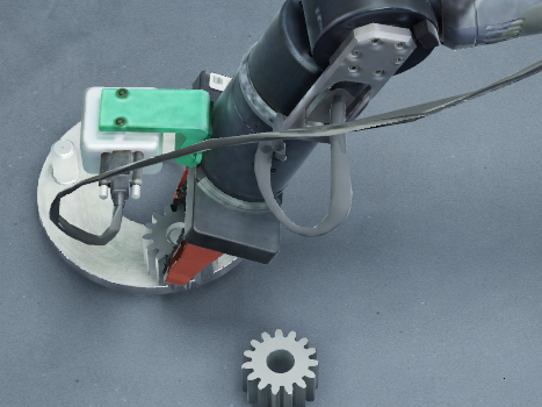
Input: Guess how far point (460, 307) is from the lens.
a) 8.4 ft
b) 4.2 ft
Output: b
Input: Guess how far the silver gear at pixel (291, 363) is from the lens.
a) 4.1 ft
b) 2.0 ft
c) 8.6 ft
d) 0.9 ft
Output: a
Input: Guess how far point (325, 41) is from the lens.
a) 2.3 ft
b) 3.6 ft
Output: b
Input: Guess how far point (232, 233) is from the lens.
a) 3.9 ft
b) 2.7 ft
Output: a
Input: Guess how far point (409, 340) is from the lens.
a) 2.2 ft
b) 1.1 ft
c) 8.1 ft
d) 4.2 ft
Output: d
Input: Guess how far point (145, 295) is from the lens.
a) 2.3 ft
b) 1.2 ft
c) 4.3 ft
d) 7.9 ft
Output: c
